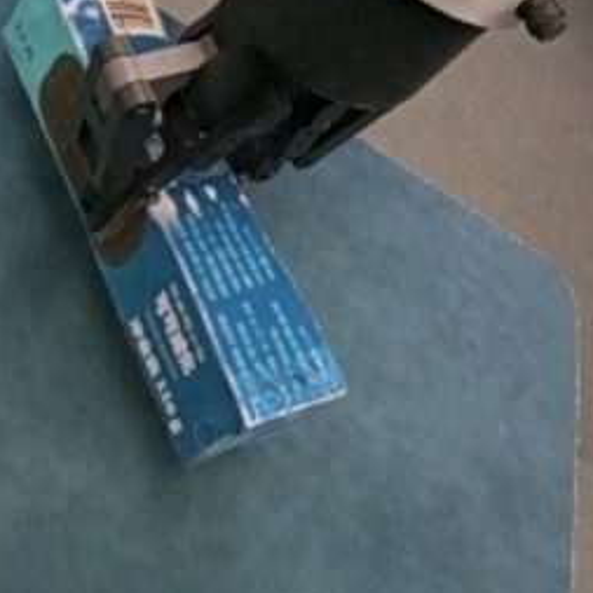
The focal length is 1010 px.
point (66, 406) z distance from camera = 392 millimetres
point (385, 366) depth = 501 millimetres
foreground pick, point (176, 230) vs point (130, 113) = point (130, 113)
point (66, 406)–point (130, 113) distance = 148 millimetres
